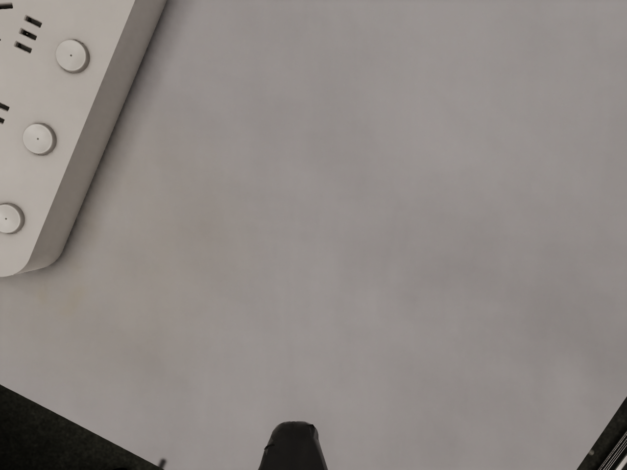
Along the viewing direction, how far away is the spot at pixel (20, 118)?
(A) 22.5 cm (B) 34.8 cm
A
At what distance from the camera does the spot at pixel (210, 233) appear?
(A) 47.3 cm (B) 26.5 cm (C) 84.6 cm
B
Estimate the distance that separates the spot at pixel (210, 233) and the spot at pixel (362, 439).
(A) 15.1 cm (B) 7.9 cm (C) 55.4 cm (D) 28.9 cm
A
